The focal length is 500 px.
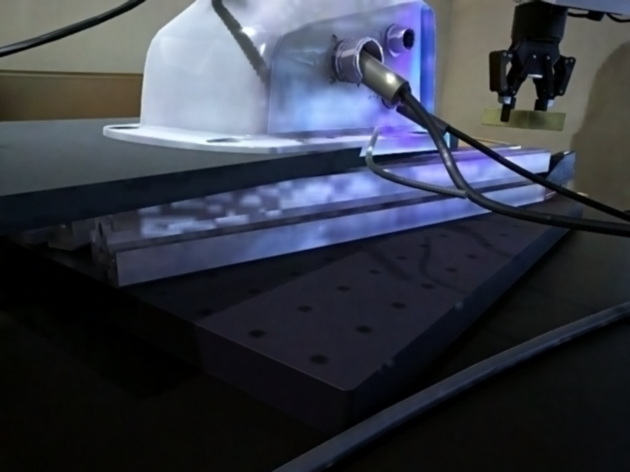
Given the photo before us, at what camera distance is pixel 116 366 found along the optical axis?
173 millimetres

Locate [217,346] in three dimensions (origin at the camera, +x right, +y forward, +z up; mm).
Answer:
(-32, 164, -36)

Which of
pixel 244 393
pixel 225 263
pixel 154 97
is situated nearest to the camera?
pixel 244 393

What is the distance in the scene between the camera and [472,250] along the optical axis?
25.6 cm

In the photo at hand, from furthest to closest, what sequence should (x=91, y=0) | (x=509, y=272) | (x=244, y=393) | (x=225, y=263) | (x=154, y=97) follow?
(x=91, y=0) → (x=154, y=97) → (x=509, y=272) → (x=225, y=263) → (x=244, y=393)

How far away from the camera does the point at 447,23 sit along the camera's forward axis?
150.2 cm

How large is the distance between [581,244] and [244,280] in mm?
239

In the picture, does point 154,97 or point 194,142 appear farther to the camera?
point 154,97

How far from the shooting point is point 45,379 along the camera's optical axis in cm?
16.4

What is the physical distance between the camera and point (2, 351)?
0.18 metres

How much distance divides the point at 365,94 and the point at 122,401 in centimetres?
20.7

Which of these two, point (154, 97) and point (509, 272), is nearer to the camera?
point (509, 272)

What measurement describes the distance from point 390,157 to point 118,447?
0.21 meters

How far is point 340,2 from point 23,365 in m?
0.22

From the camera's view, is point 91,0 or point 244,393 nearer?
point 244,393

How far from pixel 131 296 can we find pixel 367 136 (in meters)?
0.15

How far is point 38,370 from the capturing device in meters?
0.17

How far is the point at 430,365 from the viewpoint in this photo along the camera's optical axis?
0.18 m

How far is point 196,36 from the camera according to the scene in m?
0.25

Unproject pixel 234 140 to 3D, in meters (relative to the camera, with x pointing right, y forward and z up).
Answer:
(-0.039, 0.242, 0.047)

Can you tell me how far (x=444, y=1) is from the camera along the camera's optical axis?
1481mm

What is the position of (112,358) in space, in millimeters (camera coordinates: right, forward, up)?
(-73, 178, -44)

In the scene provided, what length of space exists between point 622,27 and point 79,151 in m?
1.01
